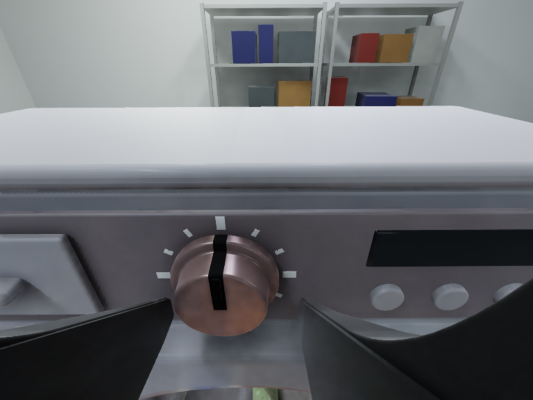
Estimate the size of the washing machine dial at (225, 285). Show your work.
True size: about 4.9 cm
Endpoints: (171, 285), (278, 285)
Size in pixels = 278 - 171 = 107 px
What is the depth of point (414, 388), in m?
0.029
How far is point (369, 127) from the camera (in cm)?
14.3
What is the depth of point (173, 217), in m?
0.100
